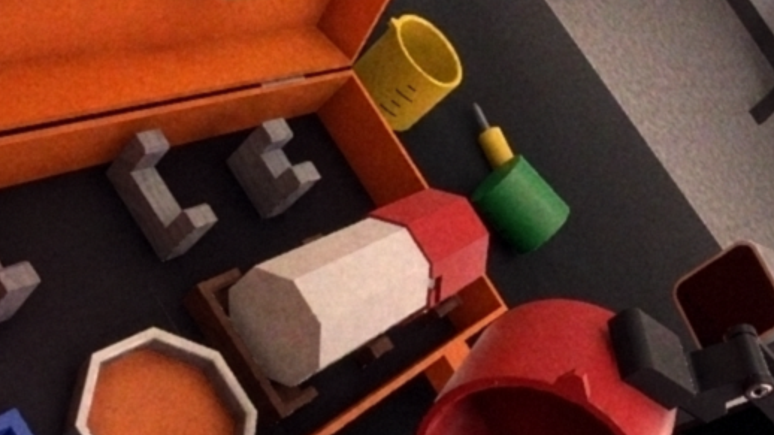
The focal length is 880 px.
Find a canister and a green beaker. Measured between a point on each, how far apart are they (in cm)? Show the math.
Canister: pixel (286, 320), depth ≈ 33.5 cm
Green beaker: pixel (511, 214), depth ≈ 50.8 cm
Gap in the image plane ≈ 12.1 cm
Depth gap = 50.8 - 33.5 = 17.3 cm
Total distance = √(gap in the image plane² + depth gap²) = √(12.1² + 17.3²) = 21.1 cm
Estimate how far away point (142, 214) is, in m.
0.35
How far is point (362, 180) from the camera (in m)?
0.46
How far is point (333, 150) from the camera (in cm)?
45.9
